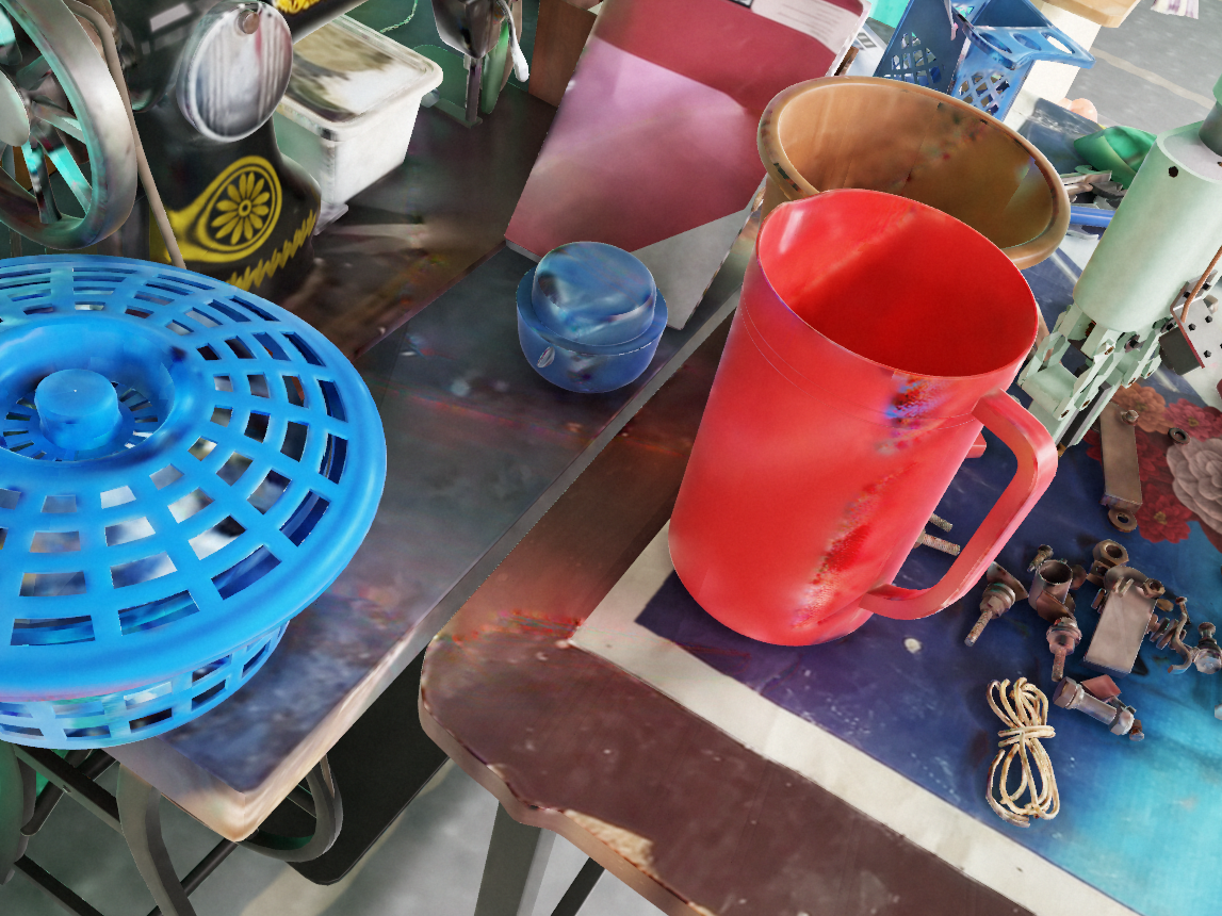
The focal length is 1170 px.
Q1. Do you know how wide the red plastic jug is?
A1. 150 mm

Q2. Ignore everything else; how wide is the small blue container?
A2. 86 mm

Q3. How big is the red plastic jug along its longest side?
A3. 211 mm

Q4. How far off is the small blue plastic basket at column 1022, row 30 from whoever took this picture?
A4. 856 mm

